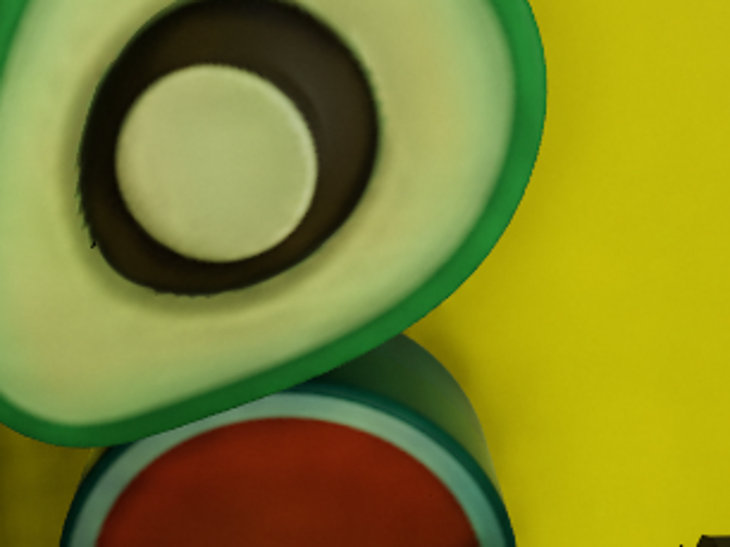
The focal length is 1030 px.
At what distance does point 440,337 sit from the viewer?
128 millimetres

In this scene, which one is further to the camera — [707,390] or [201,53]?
[707,390]

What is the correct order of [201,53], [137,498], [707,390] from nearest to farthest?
1. [201,53]
2. [137,498]
3. [707,390]

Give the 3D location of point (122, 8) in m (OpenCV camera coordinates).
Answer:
(-0.021, -0.023, 0.087)

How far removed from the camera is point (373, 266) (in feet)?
0.31

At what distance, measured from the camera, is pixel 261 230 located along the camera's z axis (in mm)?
90

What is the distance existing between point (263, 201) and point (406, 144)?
14mm

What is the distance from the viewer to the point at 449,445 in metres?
0.11

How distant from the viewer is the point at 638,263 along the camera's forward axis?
0.13 meters

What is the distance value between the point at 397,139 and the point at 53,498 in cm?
7.3

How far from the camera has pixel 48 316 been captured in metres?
0.10

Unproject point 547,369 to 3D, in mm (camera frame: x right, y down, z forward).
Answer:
(23, 12, 131)

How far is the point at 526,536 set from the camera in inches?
5.50

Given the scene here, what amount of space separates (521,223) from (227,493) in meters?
0.05

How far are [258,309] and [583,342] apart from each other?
49 mm

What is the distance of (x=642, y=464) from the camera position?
13.6cm

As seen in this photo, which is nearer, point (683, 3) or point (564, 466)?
point (683, 3)
